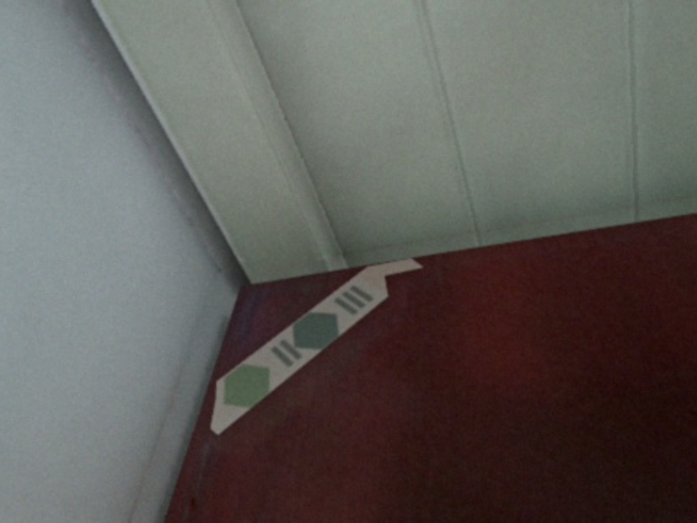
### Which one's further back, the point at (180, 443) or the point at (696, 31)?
The point at (180, 443)

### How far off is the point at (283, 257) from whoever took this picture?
Approximately 463 millimetres

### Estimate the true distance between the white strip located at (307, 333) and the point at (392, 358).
Approximately 62 millimetres

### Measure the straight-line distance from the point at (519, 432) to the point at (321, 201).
Approximately 212 millimetres

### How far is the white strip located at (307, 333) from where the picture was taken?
Approximately 383 millimetres

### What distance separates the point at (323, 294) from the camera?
Approximately 410 millimetres

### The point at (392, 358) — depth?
Approximately 349 millimetres

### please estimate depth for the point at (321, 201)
Approximately 432 millimetres

